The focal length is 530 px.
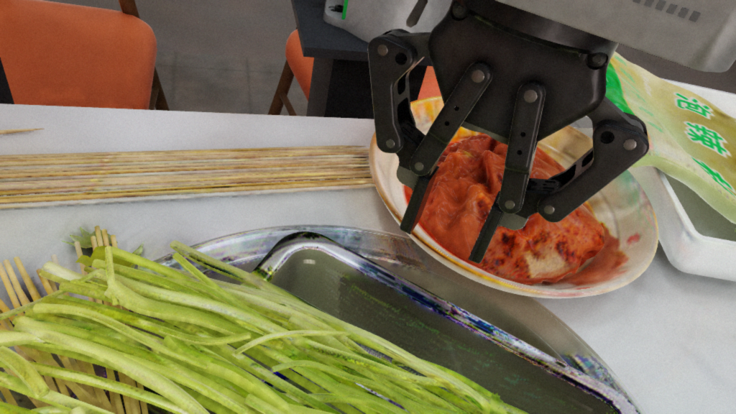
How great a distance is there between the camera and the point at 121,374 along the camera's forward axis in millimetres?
299

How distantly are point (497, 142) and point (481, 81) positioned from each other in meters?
0.240

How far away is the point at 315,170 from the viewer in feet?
1.484

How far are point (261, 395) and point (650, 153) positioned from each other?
0.346 metres

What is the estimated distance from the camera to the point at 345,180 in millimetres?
454

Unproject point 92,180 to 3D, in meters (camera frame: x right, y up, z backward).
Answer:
(-0.205, 0.020, -0.396)

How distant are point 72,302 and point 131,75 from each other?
2.831 feet

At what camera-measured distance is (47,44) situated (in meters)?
1.028

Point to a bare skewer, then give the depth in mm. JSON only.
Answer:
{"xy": [251, 152], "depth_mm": 454}

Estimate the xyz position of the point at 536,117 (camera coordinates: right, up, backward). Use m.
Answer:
(0.076, 0.040, -0.240)

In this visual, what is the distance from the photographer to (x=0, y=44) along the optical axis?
3.278ft

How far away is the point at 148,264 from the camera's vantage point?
0.286 meters

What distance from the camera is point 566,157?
50.5 centimetres

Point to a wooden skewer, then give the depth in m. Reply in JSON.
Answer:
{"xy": [88, 197], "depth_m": 0.384}

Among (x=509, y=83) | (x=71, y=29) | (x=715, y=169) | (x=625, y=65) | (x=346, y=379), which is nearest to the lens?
(x=509, y=83)

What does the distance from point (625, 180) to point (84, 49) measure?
3.310 feet

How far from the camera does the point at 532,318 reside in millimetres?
389

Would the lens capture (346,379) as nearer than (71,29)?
Yes
